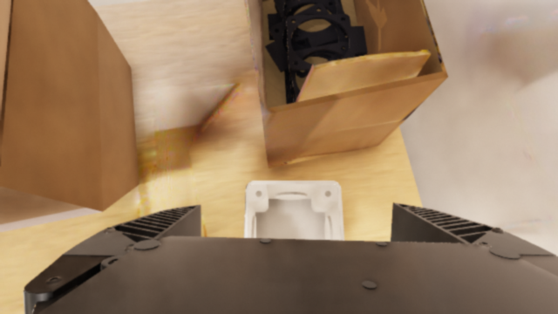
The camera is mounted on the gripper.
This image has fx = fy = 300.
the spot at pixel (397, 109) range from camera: 16.9 centimetres
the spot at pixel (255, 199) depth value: 17.2 centimetres
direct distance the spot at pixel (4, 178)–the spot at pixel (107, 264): 5.8 centimetres
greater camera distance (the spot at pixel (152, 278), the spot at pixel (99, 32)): the spot at pixel (99, 32)
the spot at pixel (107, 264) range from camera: 8.1 centimetres
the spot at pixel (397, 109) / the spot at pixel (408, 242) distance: 12.1 centimetres
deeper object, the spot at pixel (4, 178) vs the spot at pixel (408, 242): the spot at pixel (4, 178)
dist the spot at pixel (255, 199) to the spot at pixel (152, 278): 12.7 centimetres
